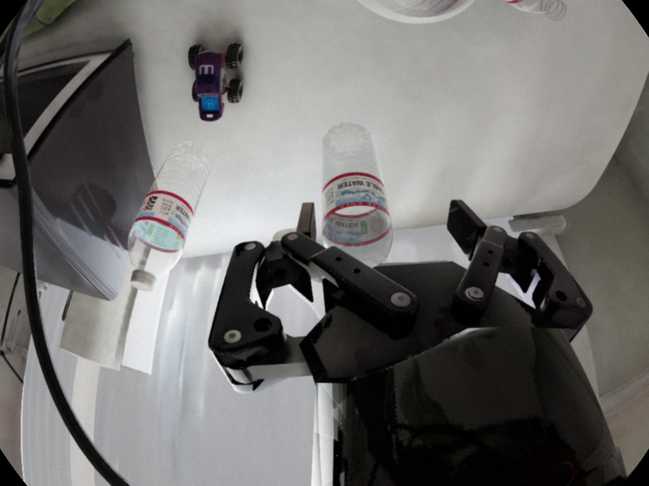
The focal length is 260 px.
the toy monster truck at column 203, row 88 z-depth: 7.8 inches.
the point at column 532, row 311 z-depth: 2.8 inches.
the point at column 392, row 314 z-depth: 2.8 inches.
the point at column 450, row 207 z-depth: 6.0 inches.
